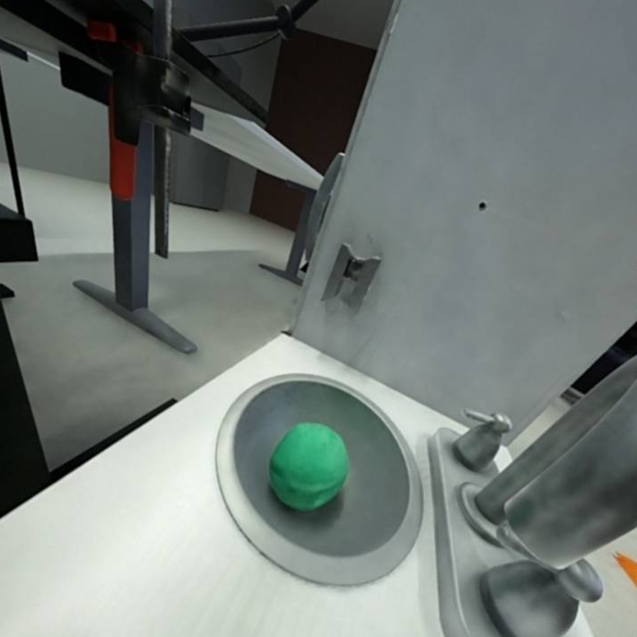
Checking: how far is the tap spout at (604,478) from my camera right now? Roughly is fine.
~6 cm
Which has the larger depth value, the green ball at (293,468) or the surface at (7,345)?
The surface at (7,345)
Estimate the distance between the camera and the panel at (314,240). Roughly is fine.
~31 cm
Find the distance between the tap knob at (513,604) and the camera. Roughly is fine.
~10 cm
